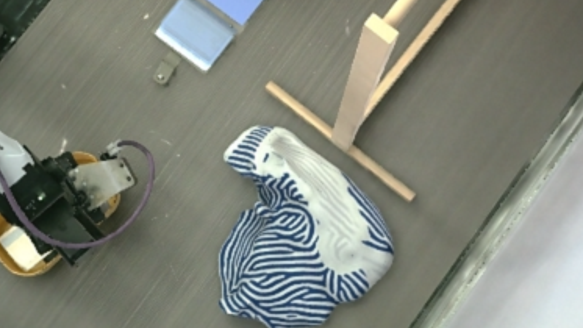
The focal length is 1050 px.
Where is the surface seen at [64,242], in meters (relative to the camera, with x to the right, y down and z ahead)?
(-0.266, 0.092, 1.238)

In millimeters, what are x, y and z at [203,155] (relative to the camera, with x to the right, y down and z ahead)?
(-126, -12, 1511)

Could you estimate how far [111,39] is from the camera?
5.042 feet

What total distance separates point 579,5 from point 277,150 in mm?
507

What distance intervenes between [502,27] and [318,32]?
273 mm

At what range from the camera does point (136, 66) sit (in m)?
1.531

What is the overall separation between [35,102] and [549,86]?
747mm

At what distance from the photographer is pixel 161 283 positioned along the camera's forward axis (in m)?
1.482

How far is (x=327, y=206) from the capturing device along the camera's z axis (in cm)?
143.0

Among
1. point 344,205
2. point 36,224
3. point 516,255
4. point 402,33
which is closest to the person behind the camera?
point 36,224

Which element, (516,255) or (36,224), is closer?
(36,224)

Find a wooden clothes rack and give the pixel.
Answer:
(352, 110)

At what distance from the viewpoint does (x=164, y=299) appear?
1478mm

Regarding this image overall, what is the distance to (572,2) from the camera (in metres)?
1.552

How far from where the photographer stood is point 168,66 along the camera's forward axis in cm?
152.2

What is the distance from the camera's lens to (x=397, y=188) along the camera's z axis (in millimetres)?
1487

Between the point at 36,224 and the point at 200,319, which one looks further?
the point at 200,319

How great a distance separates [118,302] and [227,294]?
0.507 ft
